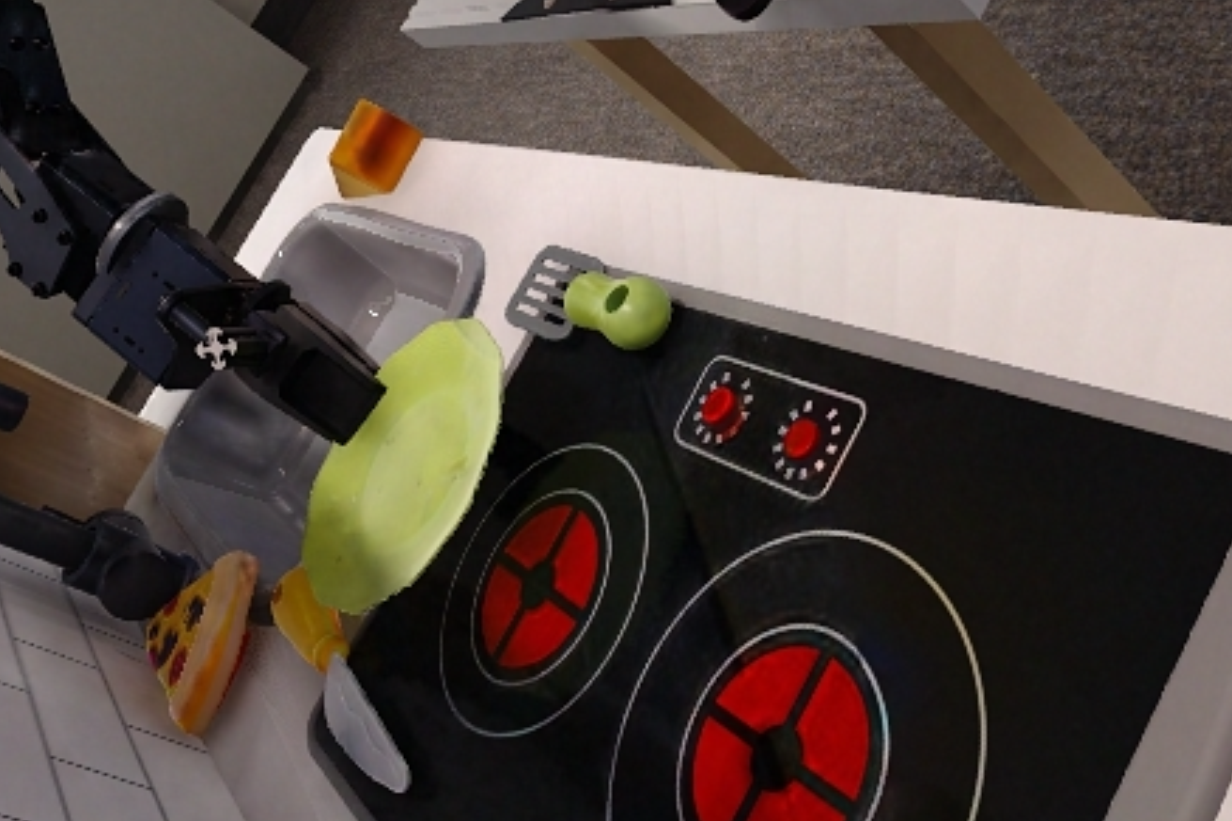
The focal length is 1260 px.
grip width for the cheese wedge @ 382,165: 1.4 inches
